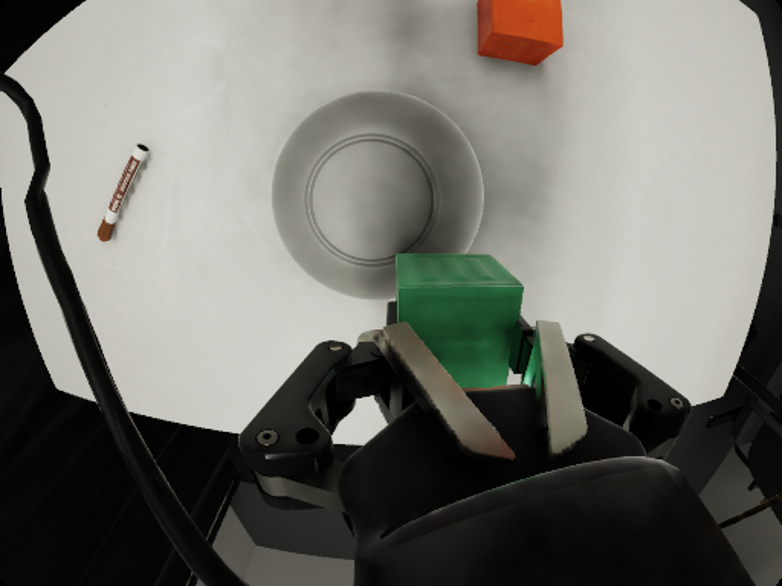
In my own camera frame, to point at the grey bowl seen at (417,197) I have to go up.
The lateral offset of the grey bowl from the gripper fingertips is thirteen millimetres left.
In the pointing direction, the distance still to close between the jaws and the grey bowl is fifty-four millimetres.
